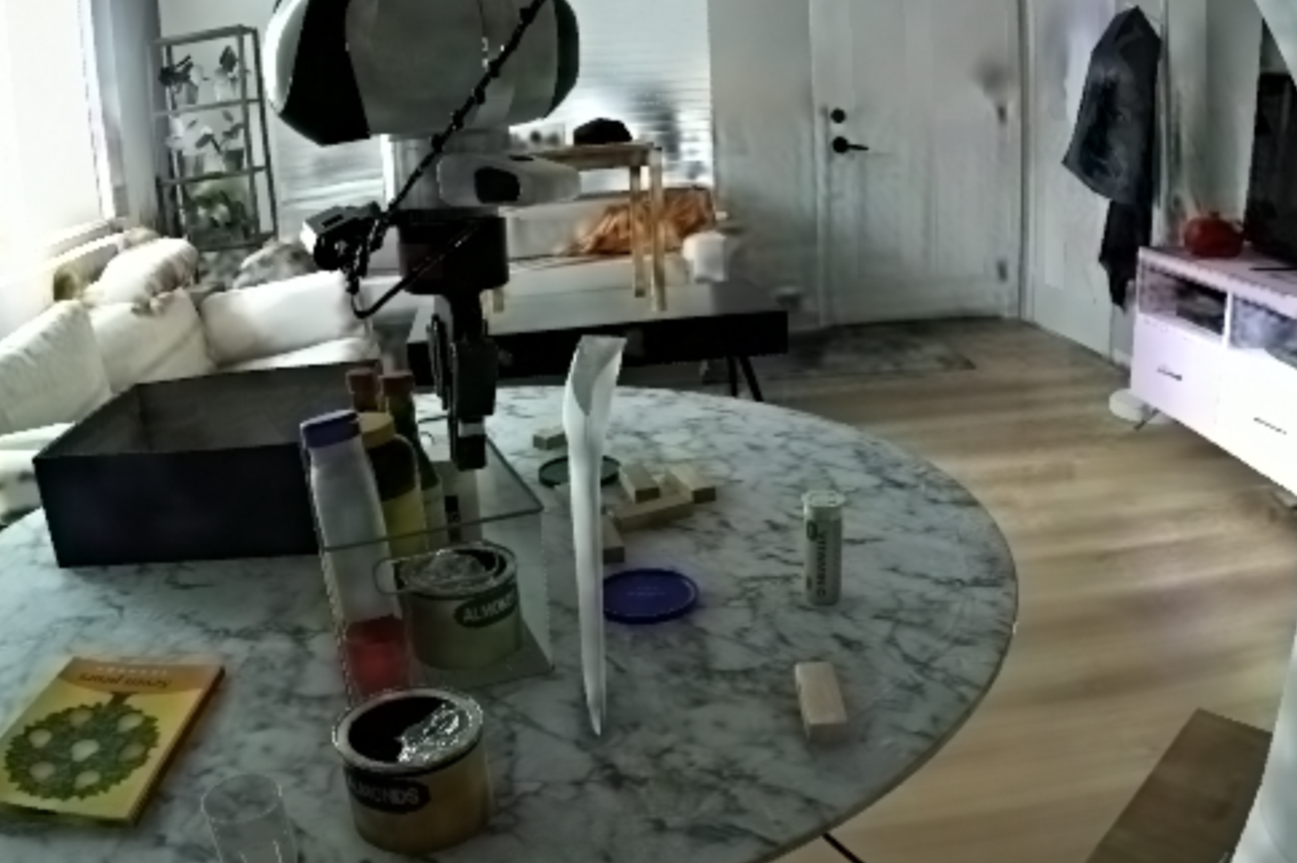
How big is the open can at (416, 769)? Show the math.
Physical size ~ 8.1 cm
Opposite edges: (345, 787), (485, 752)
Size in pixels = sqrt((485 - 345)**2 + (787 - 752)**2) = 144 px
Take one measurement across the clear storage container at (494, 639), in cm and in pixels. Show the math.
Physical size ~ 14.7 cm
Opposite edges: (327, 593), (543, 549)
Size in pixels = sqrt((543 - 327)**2 + (593 - 549)**2) = 220 px
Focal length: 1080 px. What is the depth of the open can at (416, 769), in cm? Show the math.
Distance from the camera = focal length * physical size / size in pixels = 1080 * 8.1 / 144 = 60.8 cm
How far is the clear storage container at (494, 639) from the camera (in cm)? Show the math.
Distance from the camera = focal length * physical size / size in pixels = 1080 * 14.7 / 220 = 72.2 cm
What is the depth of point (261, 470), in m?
0.948
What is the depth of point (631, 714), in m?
0.700
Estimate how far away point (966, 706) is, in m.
0.678
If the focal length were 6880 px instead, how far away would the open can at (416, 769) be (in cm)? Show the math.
Distance from the camera = focal length * physical size / size in pixels = 6880 * 8.1 / 144 = 387.0 cm
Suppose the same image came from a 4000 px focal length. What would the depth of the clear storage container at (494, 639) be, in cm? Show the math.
Distance from the camera = focal length * physical size / size in pixels = 4000 * 14.7 / 220 = 267.3 cm
